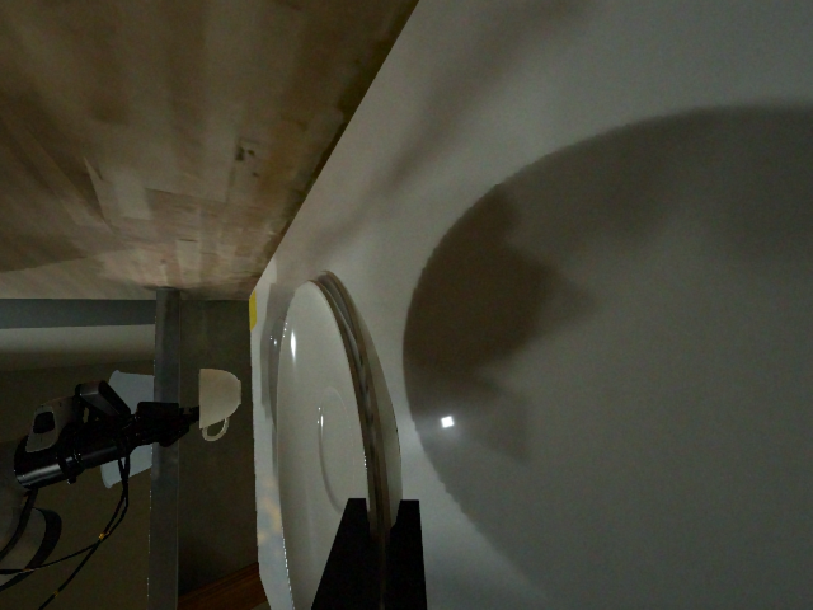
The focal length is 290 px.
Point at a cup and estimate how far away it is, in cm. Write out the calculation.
Location: (222, 392)
Edges: (220, 370), (220, 436)
Apparent size = 436 − 370 = 66 px
Real size ≈ 12.3 cm
Depth = focal length × real size ÷ apparent size = 290 × 12.3 ÷ 66 = 54.0 cm
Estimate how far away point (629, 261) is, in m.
0.09
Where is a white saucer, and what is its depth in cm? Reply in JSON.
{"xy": [388, 458], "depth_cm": 6.7}
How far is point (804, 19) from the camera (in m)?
0.06
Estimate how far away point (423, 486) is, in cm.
16.9
